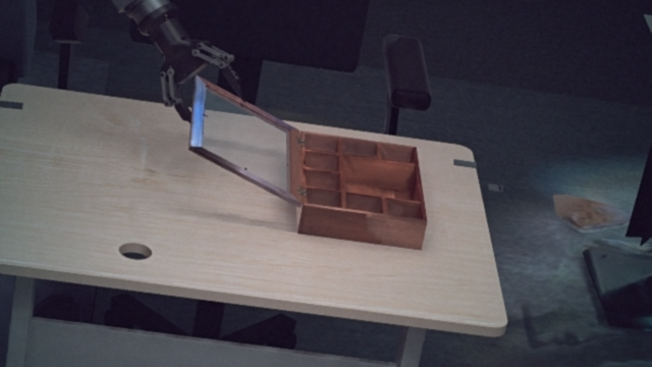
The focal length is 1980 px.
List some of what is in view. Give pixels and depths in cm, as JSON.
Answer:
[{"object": "brown wooden compartment box", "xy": [250, 149], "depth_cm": 306.1}]

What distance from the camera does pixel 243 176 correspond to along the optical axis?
2.969 m

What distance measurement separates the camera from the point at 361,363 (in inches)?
125.22

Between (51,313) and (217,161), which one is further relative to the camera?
(51,313)

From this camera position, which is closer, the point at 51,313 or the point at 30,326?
the point at 30,326

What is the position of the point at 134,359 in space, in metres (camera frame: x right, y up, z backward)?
(-0.306, -0.281, -3.166)

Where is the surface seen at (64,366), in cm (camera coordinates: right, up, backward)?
(-41.9, -29.3, -316.9)

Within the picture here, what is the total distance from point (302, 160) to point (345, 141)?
126 mm

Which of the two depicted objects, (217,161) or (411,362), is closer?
(217,161)

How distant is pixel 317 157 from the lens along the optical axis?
10.410ft

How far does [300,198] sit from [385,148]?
277 mm

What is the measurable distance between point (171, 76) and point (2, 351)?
814 millimetres

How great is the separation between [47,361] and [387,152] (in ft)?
2.118

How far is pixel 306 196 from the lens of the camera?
9.912 ft

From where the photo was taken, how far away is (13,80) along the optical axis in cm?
375.0

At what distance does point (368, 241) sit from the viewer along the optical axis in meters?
3.026

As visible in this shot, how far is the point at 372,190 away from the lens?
3.185 m

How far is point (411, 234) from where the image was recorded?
302.3cm
